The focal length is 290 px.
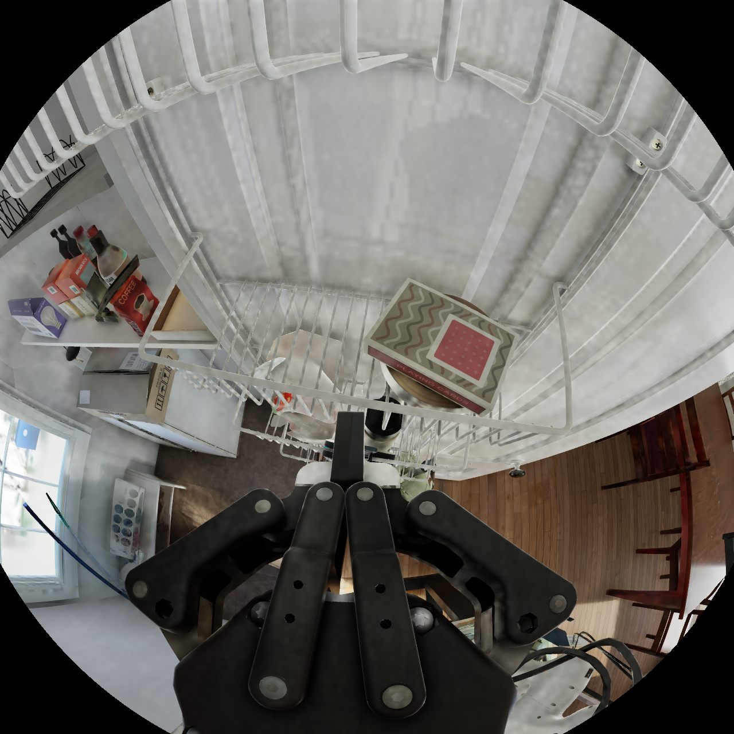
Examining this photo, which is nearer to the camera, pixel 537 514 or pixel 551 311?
pixel 551 311

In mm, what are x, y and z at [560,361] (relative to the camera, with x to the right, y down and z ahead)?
(221, -6, 277)

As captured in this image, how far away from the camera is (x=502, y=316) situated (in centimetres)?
24.2

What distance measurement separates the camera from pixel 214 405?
130.9 centimetres

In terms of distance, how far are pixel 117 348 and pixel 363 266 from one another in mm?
1190

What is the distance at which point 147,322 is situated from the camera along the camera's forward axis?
1.649 ft

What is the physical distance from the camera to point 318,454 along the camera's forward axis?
1592 millimetres

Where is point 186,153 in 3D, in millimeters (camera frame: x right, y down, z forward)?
(-125, -147, 131)

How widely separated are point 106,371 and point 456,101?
1.269m

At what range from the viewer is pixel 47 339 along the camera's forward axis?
52.2cm

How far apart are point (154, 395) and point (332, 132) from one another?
40.13 inches

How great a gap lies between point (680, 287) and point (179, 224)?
44.5 cm

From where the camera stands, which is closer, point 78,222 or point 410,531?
point 410,531

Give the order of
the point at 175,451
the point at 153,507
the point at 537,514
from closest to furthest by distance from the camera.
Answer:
the point at 153,507
the point at 537,514
the point at 175,451

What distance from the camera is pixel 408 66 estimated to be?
0.271 ft

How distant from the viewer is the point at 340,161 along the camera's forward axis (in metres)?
0.142

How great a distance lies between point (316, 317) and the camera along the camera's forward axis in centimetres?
23.3
